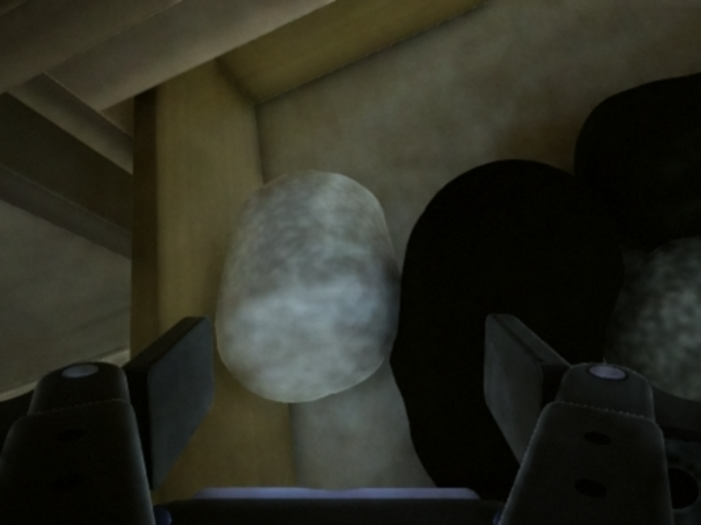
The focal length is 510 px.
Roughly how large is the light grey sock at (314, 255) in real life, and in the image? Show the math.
True span ≈ 9.0 cm
Endpoints: (297, 402), (324, 172)
Apparent span = √((324 − 297)² + (402 − 172)²) = 232 px
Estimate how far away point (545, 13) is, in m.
0.254
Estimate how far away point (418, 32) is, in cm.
28.0
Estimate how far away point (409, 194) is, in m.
0.247
